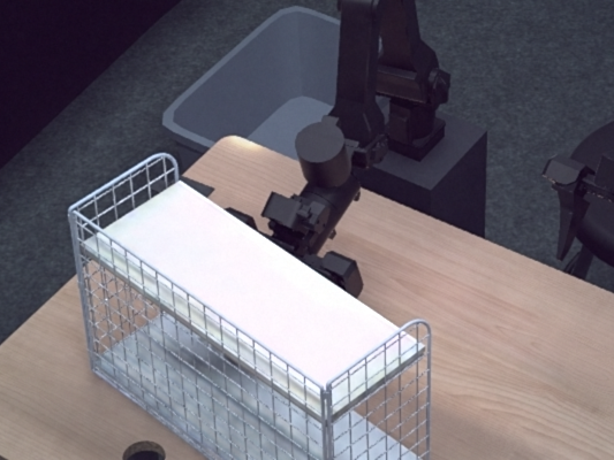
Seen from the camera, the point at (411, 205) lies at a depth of 9 feet.
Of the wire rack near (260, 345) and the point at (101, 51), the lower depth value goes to the wire rack near (260, 345).
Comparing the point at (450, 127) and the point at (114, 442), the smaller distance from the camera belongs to the point at (114, 442).
